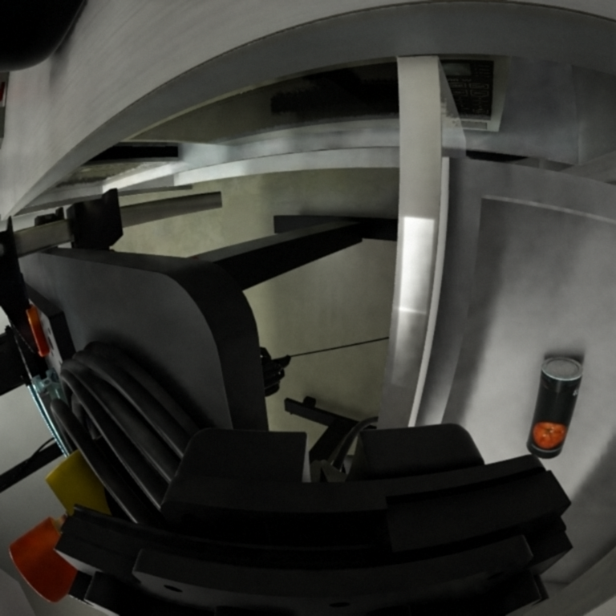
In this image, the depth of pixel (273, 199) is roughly 46.0 inches.
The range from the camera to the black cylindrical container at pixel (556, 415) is 7.6 inches.
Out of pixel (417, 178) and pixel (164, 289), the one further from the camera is pixel (417, 178).
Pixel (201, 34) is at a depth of 3.4 inches.
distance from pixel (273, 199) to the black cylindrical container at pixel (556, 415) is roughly 45.6 inches
